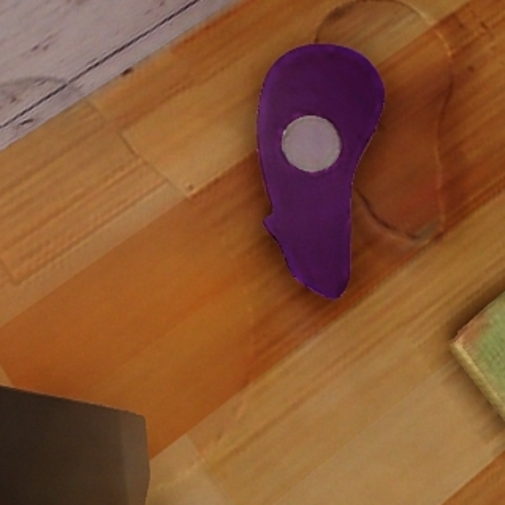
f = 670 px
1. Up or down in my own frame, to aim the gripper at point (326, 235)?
Down
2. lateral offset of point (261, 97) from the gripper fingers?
11 millimeters left
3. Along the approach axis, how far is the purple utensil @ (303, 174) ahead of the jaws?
121 millimeters
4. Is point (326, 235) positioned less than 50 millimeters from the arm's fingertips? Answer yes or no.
No
